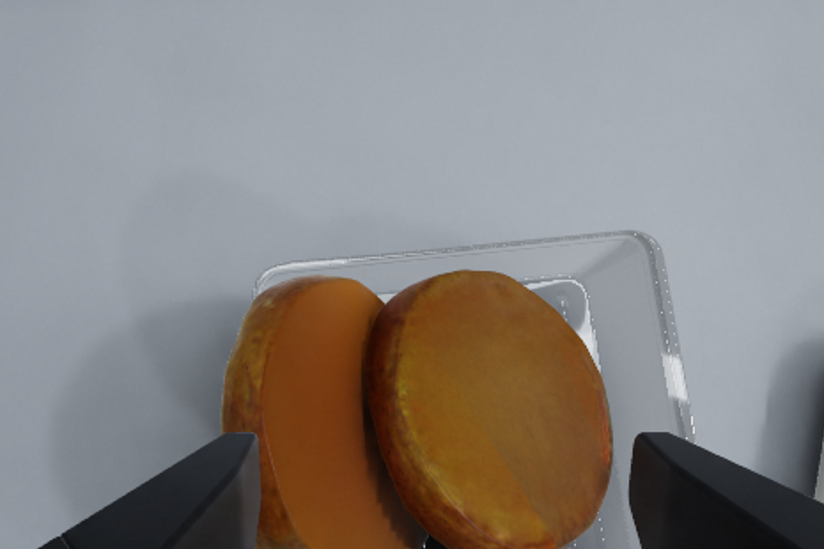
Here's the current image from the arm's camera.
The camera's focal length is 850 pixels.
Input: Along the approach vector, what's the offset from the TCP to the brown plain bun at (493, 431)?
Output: 5.6 inches
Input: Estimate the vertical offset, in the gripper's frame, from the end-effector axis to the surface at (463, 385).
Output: 2.1 inches down
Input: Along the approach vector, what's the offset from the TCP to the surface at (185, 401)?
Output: 7.1 inches
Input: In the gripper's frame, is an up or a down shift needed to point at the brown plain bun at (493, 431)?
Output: down
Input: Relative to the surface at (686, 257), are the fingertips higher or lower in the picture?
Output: lower
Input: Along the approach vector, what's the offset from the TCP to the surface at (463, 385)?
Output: 5.8 inches
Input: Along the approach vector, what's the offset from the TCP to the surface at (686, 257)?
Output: 9.0 inches
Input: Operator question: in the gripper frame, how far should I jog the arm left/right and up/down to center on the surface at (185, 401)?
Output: 3.1 inches left, 2.9 inches down
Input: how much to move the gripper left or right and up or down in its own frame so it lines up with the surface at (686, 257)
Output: 4.5 inches right, 1.4 inches down
